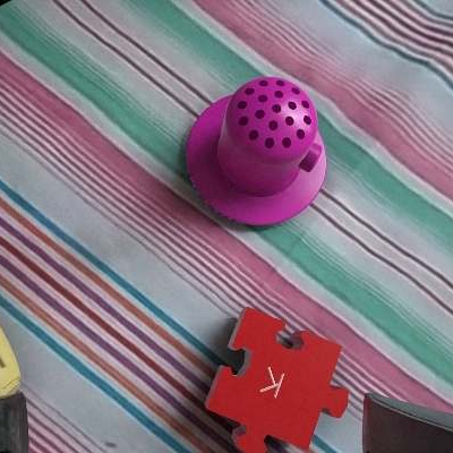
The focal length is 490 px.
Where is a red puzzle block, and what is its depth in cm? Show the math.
Pixel: (292, 382)
Endpoints: (218, 368), (340, 417)
Apparent span = √((340 − 218)² + (417 − 368)²) = 131 px
Real span ≈ 4.4 cm
Depth = focal length × real span ÷ apparent span = 490 × 4.4 ÷ 131 = 16.5 cm
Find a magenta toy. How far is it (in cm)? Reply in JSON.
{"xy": [272, 176], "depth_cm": 17.4}
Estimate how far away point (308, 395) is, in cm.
16.4
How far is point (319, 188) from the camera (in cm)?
19.7
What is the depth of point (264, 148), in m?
0.159
